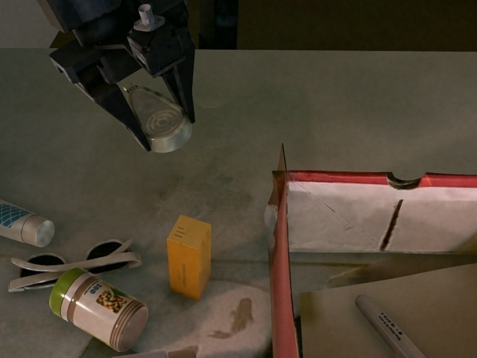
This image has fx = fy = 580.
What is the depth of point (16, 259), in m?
0.535
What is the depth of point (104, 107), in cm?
42.8
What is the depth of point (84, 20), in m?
0.407
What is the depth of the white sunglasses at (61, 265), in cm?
53.7
